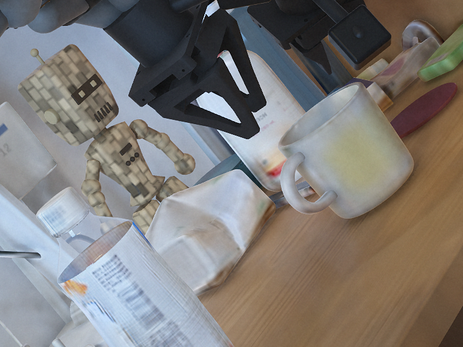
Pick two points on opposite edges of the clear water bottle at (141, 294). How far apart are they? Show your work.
True size ≈ 6.0 cm
Edge pixels: (97, 331), (173, 269)
Size in the image = sqrt((173 - 97)^2 + (331 - 269)^2) = 98 px
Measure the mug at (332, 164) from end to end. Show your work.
True size ≈ 10.8 cm
Edge pixels: (285, 197), (391, 124)
Size in the image = sqrt((391 - 285)^2 + (197 - 124)^2) = 129 px
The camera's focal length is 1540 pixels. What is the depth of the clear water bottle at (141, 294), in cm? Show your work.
Distance from the camera = focal length * true size / size in the image = 1540 * 6.0 / 98 = 94.3 cm
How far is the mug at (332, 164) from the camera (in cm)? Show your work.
Distance from the camera = focal length * true size / size in the image = 1540 * 10.8 / 129 = 128.9 cm
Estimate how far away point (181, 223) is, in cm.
139.4
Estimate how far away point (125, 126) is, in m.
1.495
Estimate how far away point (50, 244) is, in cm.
146.8
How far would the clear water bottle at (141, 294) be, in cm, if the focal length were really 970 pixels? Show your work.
Distance from the camera = focal length * true size / size in the image = 970 * 6.0 / 98 = 59.4 cm
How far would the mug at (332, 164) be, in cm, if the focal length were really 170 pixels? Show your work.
Distance from the camera = focal length * true size / size in the image = 170 * 10.8 / 129 = 14.2 cm
